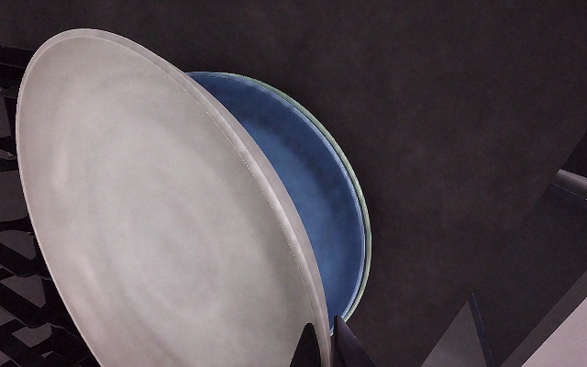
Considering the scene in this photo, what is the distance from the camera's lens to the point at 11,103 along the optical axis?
0.849 feet

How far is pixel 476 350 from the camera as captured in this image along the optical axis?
3.017 ft

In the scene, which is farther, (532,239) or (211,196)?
(532,239)

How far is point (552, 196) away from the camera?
452 mm

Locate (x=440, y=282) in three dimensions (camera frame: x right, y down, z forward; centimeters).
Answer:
(8.9, 6.0, 16.3)

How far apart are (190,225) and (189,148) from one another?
0.119 feet

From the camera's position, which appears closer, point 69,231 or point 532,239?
point 69,231

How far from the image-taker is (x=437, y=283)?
164 mm

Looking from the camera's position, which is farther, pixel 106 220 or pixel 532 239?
pixel 532 239

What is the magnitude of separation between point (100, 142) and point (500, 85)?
20.5 centimetres

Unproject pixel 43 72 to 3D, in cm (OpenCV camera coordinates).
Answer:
(-10.7, -4.7, 11.5)

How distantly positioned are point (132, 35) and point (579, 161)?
82.9 cm

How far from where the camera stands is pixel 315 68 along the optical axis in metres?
0.160

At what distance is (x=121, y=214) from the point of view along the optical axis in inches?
6.04

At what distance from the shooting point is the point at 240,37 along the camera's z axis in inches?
6.79

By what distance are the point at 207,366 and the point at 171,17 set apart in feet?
0.733

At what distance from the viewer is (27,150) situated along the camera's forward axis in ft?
0.480

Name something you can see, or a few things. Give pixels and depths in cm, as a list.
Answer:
- white plate (104, 121): 13.8 cm
